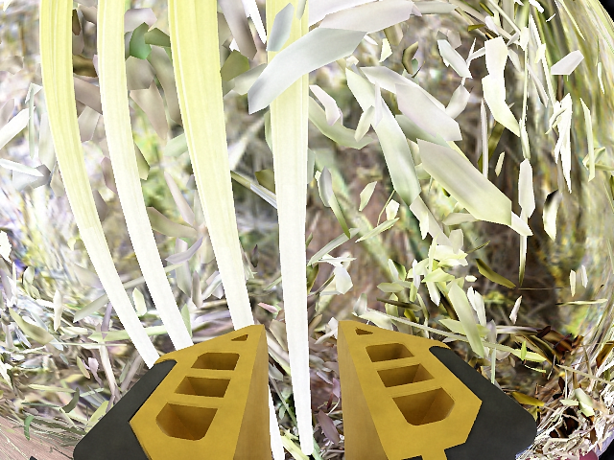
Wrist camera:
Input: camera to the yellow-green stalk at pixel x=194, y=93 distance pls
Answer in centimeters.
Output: Around 6.3 cm
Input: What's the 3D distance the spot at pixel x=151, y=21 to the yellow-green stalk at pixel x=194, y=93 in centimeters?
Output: Around 4.0 cm
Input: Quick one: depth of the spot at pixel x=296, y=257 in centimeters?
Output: Around 8.4 cm
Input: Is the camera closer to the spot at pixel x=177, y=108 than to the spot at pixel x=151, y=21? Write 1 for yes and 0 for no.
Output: 0
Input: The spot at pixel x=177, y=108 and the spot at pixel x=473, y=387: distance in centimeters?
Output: Around 13.9 cm
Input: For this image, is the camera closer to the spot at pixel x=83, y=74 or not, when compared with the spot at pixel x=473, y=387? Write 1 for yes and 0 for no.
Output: 0
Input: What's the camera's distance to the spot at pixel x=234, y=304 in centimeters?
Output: Around 9.1 cm
